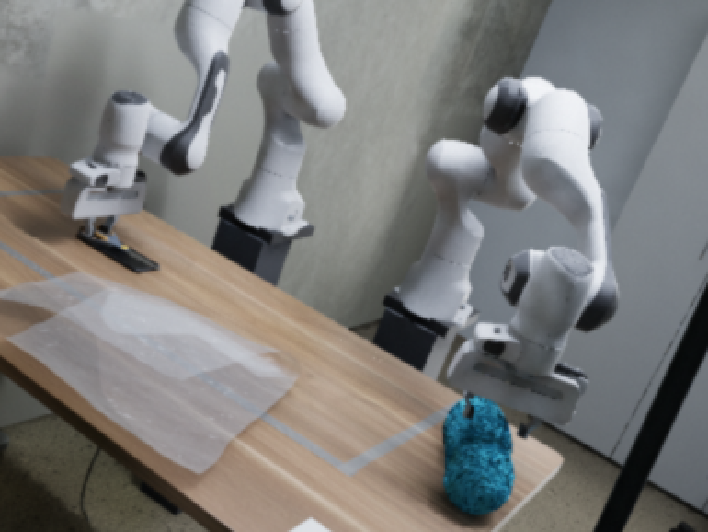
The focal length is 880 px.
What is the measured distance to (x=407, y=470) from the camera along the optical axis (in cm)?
139.1

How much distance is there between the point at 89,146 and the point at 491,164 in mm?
1078

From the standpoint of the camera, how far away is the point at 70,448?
2563 mm

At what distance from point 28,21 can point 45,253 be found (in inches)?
24.51

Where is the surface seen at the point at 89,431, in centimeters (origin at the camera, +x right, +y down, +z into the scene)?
(-37.1, 23.2, 121.7)

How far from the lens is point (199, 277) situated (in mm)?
1830

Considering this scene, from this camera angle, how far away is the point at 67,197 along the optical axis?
5.601ft

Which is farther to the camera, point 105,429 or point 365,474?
point 365,474

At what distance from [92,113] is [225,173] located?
607 mm

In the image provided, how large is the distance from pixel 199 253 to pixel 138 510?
0.88m

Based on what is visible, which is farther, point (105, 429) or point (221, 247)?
point (221, 247)

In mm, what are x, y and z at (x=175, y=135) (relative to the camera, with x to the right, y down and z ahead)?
(-352, -256, 1749)

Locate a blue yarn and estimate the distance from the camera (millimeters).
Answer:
[475,488], 1295 millimeters

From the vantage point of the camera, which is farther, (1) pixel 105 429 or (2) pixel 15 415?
(2) pixel 15 415

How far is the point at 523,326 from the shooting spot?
4.276 feet

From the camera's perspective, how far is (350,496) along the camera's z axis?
126.8cm

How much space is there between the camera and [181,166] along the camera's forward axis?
1.76m

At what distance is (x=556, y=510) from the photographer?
3.21m
